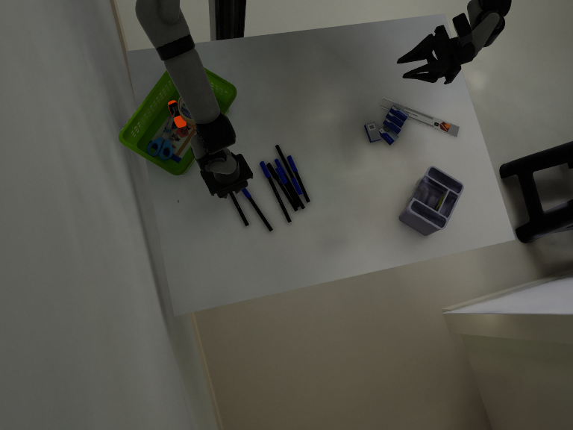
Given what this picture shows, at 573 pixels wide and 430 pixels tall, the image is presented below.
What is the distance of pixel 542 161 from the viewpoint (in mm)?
1842

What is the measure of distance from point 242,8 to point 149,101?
534 millimetres

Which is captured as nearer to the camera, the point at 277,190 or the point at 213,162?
the point at 213,162

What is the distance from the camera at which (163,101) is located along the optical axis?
1077 mm

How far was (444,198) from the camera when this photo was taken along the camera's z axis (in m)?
1.038

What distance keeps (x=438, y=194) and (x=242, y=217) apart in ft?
1.645

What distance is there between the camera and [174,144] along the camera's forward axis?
1074mm

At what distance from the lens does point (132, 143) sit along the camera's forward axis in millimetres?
1031

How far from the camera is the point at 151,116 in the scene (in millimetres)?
1061

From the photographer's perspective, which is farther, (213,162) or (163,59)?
(213,162)

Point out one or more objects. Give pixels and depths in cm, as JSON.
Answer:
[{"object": "gray organizer", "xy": [436, 193], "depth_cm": 109.0}, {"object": "green plastic basket", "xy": [145, 131], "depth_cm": 106.5}]

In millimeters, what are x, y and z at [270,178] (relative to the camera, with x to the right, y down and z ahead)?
(-41, -91, 1080)

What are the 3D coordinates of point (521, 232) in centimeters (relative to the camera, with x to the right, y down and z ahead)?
(109.4, 8.1, 198.5)

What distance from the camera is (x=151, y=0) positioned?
0.666 m

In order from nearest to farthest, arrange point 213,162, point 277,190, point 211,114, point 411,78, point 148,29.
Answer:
point 148,29 → point 211,114 → point 213,162 → point 411,78 → point 277,190

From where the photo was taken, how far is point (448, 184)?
1.081 meters

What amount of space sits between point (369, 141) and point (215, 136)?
1.714 feet

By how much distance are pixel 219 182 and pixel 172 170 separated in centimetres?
13.0
